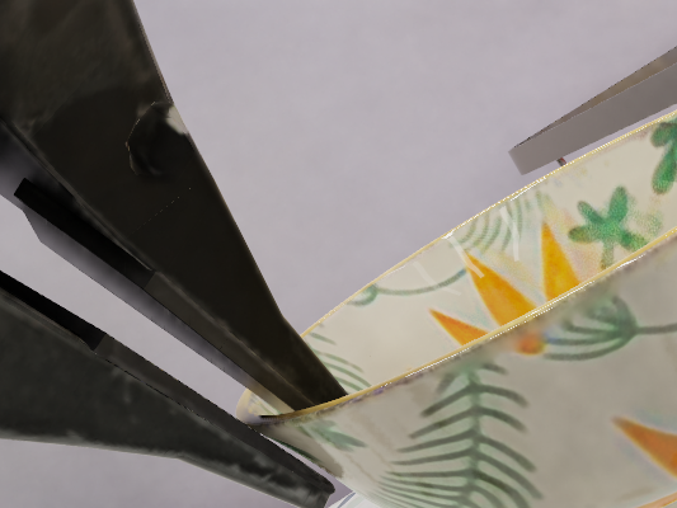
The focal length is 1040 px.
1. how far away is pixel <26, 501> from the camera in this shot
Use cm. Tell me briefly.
It's roughly 56.3 cm from the lens.
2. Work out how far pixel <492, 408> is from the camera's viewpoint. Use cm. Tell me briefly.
Maybe 14.0 cm.
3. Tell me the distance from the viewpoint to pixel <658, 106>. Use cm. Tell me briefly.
Roughly 40.7 cm.
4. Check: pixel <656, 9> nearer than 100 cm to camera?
yep
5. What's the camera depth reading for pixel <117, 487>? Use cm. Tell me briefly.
Roughly 57.0 cm.
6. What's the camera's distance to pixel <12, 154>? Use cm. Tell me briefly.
I'd say 11.5 cm.
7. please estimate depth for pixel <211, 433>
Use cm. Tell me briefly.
Depth: 15.0 cm.
